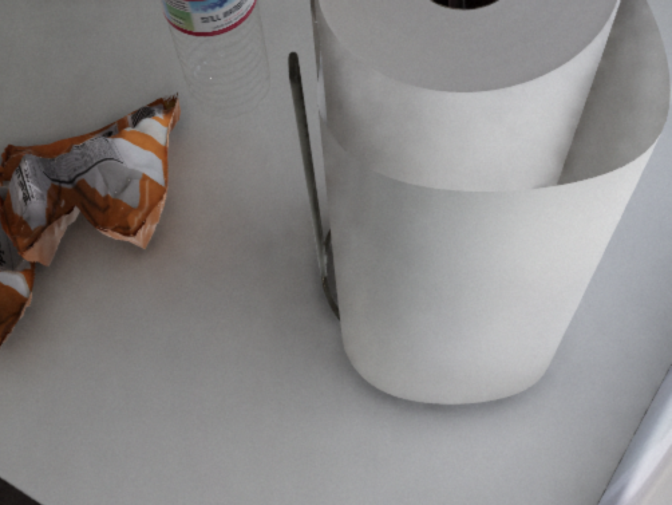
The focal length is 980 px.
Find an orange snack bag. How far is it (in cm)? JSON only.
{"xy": [123, 168], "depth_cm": 64.8}
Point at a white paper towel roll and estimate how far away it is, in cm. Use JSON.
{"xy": [471, 295], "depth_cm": 44.7}
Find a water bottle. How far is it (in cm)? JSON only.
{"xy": [224, 52], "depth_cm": 64.8}
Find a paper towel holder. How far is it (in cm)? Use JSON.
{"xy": [297, 102], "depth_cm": 46.4}
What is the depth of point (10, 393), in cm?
66.4
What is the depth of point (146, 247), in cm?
69.2
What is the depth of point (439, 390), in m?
0.582
